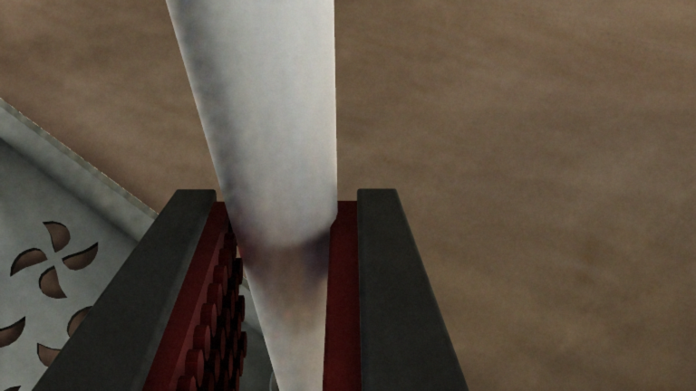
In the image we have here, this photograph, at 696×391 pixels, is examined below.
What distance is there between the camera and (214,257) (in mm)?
84

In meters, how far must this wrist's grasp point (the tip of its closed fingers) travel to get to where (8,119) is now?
0.13

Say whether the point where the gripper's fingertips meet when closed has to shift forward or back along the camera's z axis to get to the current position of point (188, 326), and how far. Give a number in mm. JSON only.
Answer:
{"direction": "back", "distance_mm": 28}

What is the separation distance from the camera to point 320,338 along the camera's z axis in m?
0.12

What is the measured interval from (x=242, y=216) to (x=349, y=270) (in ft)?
0.04

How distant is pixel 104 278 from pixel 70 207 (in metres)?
0.02

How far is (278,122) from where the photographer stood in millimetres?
65

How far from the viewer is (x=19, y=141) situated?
209 mm

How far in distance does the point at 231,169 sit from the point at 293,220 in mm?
11

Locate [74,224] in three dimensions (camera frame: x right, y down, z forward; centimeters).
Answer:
(-6.9, 0.7, 20.8)

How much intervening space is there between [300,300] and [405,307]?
3.2cm

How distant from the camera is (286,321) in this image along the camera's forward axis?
0.359 feet

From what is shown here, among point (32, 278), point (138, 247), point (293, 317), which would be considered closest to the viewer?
point (138, 247)

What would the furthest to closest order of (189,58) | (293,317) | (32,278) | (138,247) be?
(32,278) → (293,317) → (138,247) → (189,58)

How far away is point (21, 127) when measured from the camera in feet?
0.65

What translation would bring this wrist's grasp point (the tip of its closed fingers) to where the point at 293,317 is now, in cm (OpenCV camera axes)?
(0.0, 0.5, 0.9)

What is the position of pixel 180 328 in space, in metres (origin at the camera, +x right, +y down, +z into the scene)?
(-0.014, 0.011, 0.070)

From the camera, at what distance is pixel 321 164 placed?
7.6cm

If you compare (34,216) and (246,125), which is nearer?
(246,125)

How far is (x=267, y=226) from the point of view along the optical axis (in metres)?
0.08

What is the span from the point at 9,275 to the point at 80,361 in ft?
0.49

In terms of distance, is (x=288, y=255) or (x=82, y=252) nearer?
(x=288, y=255)

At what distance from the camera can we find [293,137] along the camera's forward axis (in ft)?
0.22

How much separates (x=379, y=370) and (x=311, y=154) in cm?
2.0

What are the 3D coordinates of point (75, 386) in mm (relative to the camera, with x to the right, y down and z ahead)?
(-20, 14, 61)
